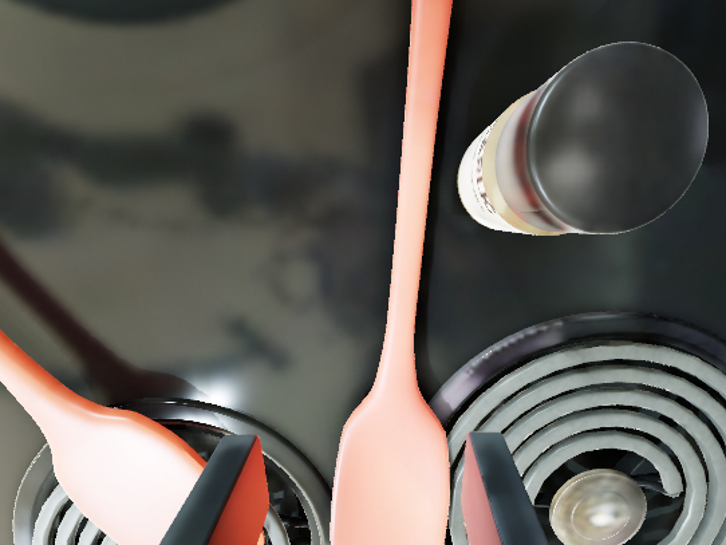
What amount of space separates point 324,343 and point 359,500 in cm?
7.9

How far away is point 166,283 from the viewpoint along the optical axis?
0.589 feet

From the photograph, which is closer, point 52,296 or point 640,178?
point 640,178

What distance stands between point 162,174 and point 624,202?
180mm

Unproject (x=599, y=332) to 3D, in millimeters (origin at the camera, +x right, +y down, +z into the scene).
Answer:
(115, 30, 165)

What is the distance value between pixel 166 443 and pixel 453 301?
0.151 meters

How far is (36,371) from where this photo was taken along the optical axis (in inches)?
6.69

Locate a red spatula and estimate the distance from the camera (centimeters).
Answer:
[401, 474], 17.1 centimeters

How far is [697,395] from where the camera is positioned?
15.8cm

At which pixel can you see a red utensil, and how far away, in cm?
(135,485), 17.3 cm

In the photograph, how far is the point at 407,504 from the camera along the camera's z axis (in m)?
0.172

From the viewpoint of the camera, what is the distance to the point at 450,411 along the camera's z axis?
0.176 meters

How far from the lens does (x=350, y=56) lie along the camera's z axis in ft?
0.520

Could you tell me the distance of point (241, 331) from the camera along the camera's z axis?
0.594 feet

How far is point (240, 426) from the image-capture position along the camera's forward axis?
7.28 inches

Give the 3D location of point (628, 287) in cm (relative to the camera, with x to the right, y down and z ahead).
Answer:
(12.9, 0.7, 16.5)

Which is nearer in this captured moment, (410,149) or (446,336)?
(410,149)

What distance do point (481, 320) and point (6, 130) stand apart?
0.235m
